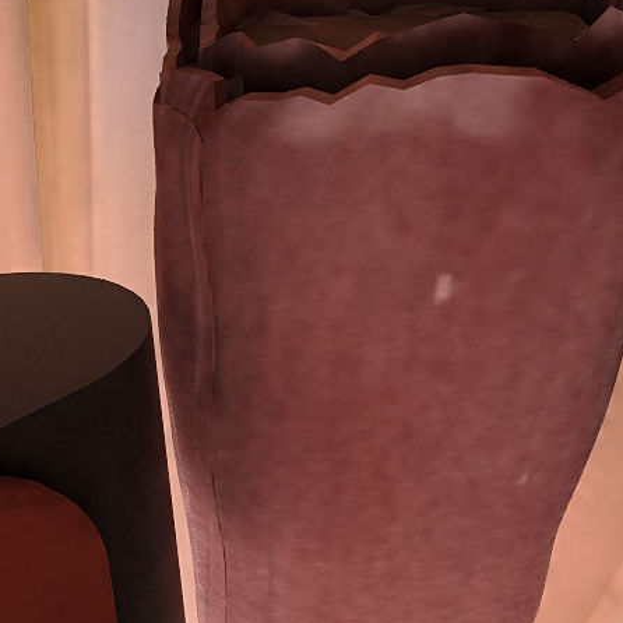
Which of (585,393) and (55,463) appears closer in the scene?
(55,463)

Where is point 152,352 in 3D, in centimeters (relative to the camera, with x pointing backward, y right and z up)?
(-6.0, -1.1, -0.3)

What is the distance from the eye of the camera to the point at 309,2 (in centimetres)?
6.3

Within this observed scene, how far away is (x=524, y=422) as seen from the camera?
2.83 inches

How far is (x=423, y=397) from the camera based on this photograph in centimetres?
6.8

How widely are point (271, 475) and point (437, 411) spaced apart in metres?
0.01

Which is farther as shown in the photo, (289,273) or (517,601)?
(517,601)

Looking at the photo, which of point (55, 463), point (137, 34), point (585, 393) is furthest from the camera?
point (137, 34)

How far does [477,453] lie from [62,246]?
87mm

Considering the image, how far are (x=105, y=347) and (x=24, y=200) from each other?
0.331 feet

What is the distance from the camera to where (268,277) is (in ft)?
0.20

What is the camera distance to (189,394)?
0.07 meters

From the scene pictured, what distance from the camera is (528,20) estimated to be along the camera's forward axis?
0.06m

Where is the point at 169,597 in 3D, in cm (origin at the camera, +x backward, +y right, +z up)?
(-6.5, -1.0, -2.1)

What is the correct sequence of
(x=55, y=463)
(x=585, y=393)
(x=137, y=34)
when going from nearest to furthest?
1. (x=55, y=463)
2. (x=585, y=393)
3. (x=137, y=34)

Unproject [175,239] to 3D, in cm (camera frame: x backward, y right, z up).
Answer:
(-6.3, -1.0, 0.5)

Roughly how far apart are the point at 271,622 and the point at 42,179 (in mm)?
77

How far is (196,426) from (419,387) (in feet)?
0.06

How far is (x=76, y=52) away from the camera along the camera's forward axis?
11.4 cm

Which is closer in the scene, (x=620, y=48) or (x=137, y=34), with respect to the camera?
(x=620, y=48)

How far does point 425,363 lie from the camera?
0.07 meters

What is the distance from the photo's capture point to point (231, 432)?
2.83 inches
